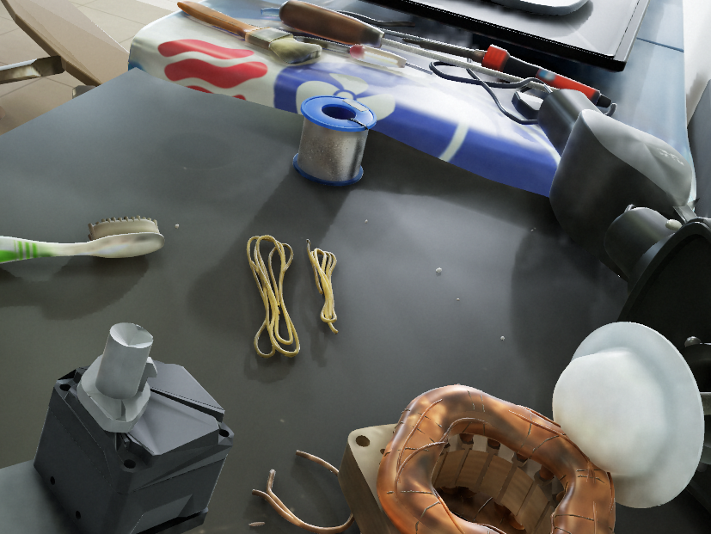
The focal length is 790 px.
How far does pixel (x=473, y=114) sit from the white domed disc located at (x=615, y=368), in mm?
Around 502 mm, point to point.
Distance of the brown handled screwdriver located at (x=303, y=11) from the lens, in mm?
Its depth is about 820 mm.
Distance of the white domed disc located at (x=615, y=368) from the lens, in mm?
Looks like 272 mm.
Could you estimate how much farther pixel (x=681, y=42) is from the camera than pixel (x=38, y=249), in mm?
Around 714 mm deeper.
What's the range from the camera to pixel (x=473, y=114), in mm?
That's 742 mm.
